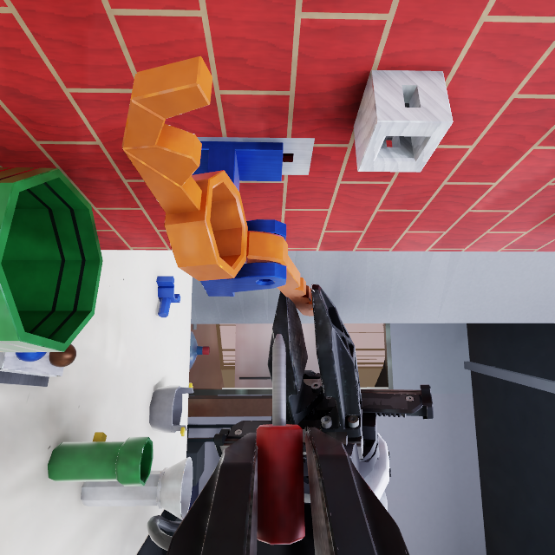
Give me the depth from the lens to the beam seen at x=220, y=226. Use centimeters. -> 12.0 centimetres.
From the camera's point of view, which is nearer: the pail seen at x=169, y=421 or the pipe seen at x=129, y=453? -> The pipe.
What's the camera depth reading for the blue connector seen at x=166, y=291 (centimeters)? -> 46.8 centimetres.
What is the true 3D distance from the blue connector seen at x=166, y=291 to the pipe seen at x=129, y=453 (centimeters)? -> 25.4 centimetres.
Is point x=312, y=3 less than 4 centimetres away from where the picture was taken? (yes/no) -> No.
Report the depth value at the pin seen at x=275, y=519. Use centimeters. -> 9.3 centimetres.
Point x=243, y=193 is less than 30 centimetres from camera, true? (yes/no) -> Yes.
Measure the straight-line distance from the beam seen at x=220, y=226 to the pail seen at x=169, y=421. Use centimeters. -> 38.1 centimetres.
